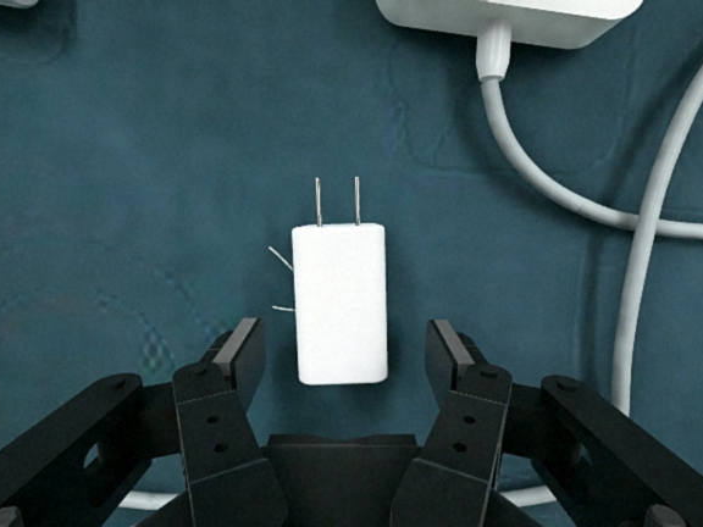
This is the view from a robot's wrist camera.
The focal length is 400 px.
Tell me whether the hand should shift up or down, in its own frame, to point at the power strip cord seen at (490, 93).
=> up
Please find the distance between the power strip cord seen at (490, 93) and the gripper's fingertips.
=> 10.9 cm
